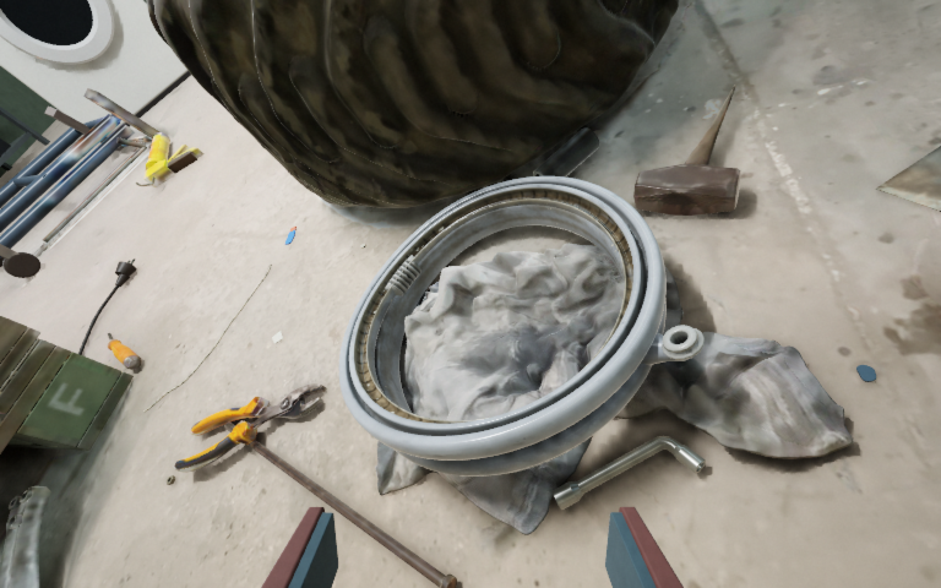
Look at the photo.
can u tell if the large grey ring at pixel (594, 219) is left or right of gripper
Reply in plain English. Answer: Should be right.
gripper to the long rusty rod at pixel (434, 575): go left or go right? Reply in plain English. Answer: Left.
The point at (435, 446) — left of the gripper or not? Yes or no? Answer: yes
How should I move, left or right, to get my gripper in line with the chrome socket wrench at pixel (569, 491)? Reply in plain English. Answer: For the chrome socket wrench at pixel (569, 491), it's right.
What about the sledgehammer at pixel (685, 192), within 700 mm of the jaw tips? Yes or no? Answer: yes
gap between jaw tips and the point at (614, 387)? Reply in plain English. Answer: Close to 189 mm.
whats the distance gripper tips -> the point at (596, 188)
Reply in plain English. Answer: 371 mm from the fingertips.
